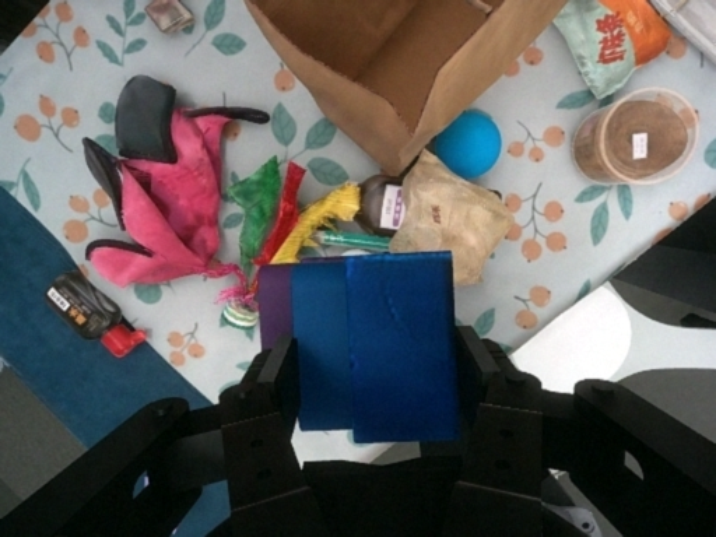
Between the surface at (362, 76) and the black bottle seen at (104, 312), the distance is 14.6 inches.
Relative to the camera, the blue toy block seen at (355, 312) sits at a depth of 5.7 inches.
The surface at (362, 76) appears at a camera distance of 17.7 inches.
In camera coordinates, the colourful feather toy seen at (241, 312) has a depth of 18.1 inches.
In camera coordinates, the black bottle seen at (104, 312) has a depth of 18.7 inches.
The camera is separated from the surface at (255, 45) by 17.8 inches.
